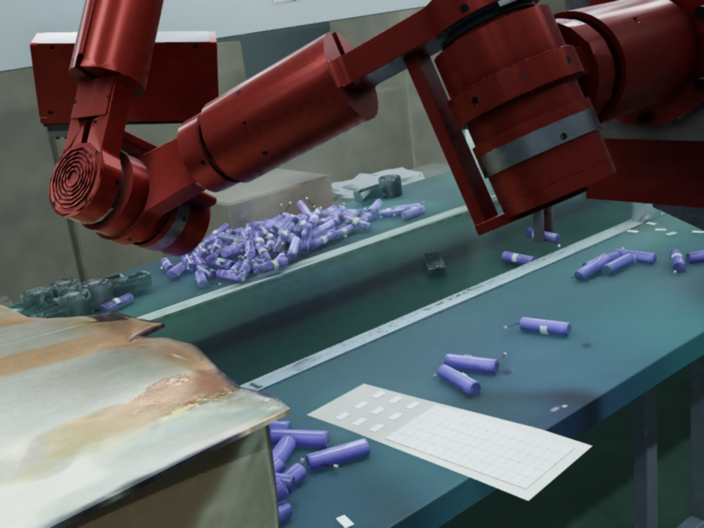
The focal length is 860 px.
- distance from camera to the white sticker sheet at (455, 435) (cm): 94.6
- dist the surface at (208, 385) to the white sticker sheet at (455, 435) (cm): 36.5
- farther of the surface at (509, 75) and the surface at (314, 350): surface at (314, 350)
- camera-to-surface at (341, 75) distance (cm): 57.2
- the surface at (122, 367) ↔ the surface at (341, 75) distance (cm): 32.4
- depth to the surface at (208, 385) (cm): 67.4
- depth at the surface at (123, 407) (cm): 65.2
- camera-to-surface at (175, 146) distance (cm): 66.9
